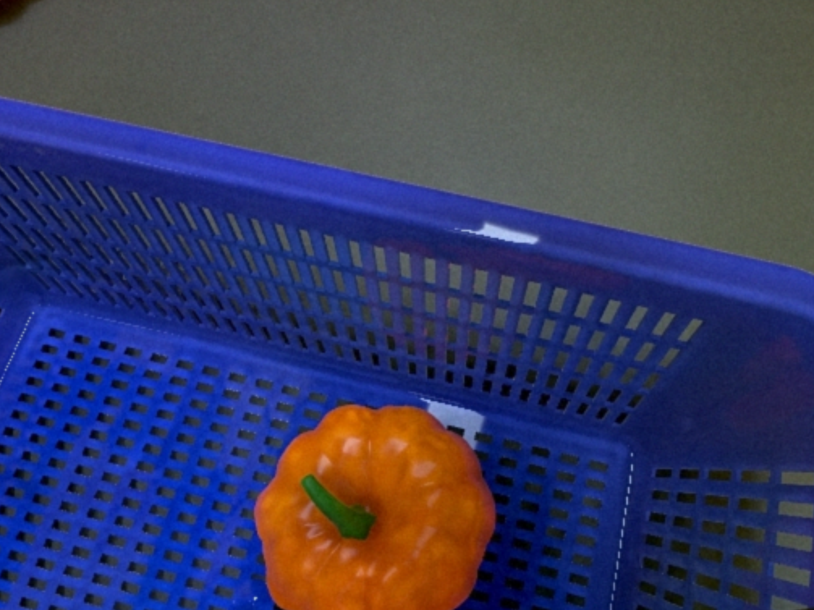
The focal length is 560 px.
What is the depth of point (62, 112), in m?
0.159
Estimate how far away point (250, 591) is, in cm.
21.2
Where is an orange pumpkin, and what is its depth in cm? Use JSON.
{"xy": [382, 481], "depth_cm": 18.4}
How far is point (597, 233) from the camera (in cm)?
14.7
